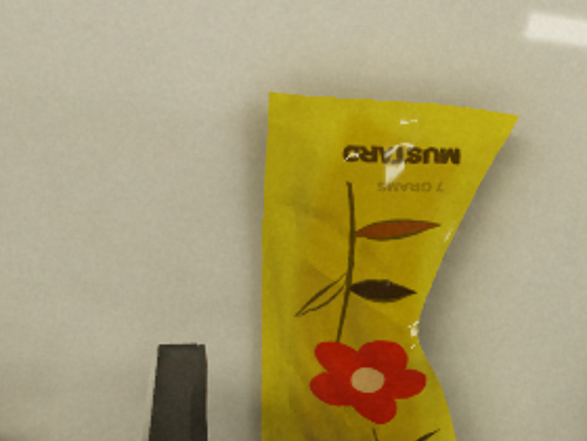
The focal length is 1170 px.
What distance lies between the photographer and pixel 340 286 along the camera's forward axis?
19.0 centimetres

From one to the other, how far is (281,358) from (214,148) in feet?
0.124

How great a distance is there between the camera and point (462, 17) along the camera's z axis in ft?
0.615

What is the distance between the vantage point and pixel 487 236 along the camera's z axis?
0.199 metres

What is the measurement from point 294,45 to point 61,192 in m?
0.044

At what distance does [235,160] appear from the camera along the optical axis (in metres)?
0.191

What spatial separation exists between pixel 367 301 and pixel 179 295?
1.26 inches

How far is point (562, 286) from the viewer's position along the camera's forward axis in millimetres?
203

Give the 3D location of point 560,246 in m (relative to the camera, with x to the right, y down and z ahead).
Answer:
(0.044, 0.005, 0.200)

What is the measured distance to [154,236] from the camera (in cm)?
19.3

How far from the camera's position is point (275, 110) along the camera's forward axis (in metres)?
0.184

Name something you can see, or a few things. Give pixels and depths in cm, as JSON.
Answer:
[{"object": "yellow packet", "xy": [386, 198], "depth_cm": 18.7}]

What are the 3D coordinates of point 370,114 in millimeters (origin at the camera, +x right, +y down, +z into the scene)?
(12, -16, 184)

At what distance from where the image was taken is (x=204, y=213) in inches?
7.58
